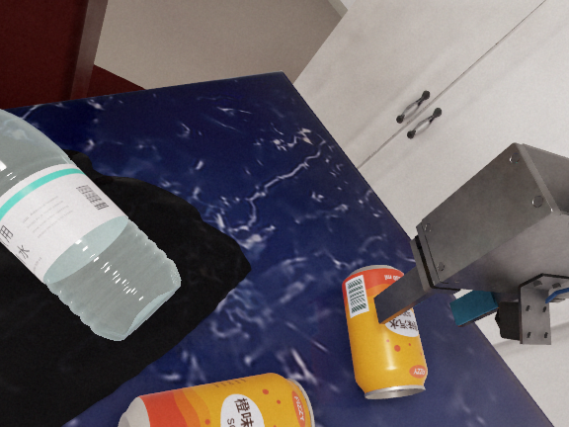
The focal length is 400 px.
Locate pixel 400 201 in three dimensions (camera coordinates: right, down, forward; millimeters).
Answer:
(411, -43, 1363)

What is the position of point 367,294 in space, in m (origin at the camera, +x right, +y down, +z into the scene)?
(0.080, 0.076, 0.367)

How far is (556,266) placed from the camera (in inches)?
8.72

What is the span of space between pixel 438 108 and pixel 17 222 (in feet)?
3.829

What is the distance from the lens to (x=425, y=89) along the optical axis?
3.872 feet

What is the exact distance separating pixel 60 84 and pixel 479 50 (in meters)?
1.004

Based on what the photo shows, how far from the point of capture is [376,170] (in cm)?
138.4

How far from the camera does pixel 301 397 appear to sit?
276 mm

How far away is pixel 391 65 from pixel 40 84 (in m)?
0.958

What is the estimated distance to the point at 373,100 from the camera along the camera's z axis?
130.2cm

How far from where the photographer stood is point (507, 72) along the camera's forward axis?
1.024m

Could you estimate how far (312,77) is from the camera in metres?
1.429

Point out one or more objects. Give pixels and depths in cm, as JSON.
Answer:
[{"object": "clear water bottle", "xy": [16, 162], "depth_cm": 24.2}]

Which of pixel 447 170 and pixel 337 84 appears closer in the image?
pixel 447 170

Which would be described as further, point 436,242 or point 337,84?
point 337,84

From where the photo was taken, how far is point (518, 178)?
18.8 centimetres

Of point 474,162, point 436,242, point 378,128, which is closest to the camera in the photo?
point 436,242

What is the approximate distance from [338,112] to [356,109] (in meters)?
0.075
